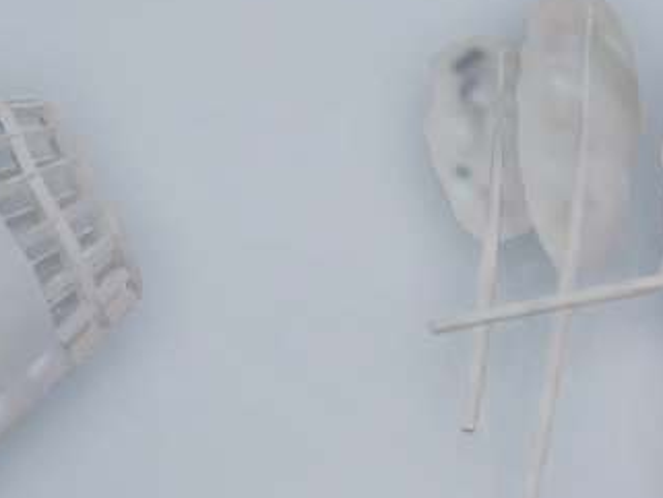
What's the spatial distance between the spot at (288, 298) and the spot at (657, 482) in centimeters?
That's roughly 4.4 cm.
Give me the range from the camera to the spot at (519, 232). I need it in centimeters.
22.8 cm.
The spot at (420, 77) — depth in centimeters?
24.0 cm.
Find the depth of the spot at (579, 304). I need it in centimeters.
I'd estimate 22.0 cm.
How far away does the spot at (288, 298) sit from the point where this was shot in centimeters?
The camera is 22.3 cm from the spot at (288, 298).
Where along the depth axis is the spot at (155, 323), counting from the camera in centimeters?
About 21.8 cm.
